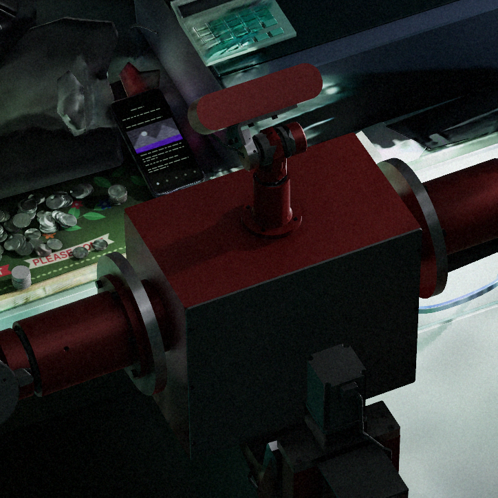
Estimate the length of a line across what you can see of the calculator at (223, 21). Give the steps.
True size ≈ 13.5 cm
Edge pixels: (186, 34), (277, 3)
Size in the image = √((277 - 186)² + (34 - 3)²) = 96 px
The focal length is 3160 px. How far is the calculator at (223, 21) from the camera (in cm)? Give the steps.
Depth = focal length · true size / size in the image = 3160 · 13.5 / 96 = 444.4 cm
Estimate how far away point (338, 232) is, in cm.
370.1
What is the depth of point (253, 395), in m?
3.783
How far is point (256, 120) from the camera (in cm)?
361.4
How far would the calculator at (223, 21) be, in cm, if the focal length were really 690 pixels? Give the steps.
Depth = focal length · true size / size in the image = 690 · 13.5 / 96 = 97.0 cm
